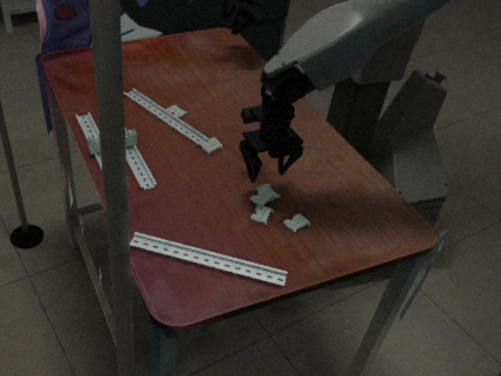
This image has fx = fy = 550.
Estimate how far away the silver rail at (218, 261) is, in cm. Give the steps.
True size ≈ 29.3 cm
Endpoints: (133, 238), (285, 279)
Apparent size = √((285 - 133)² + (279 - 238)²) = 157 px
Depth = focal length · true size / apparent size = 550 · 29.3 / 157 = 102.6 cm
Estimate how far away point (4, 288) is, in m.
1.849
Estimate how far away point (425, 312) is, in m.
1.901
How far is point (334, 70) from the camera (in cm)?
94.8
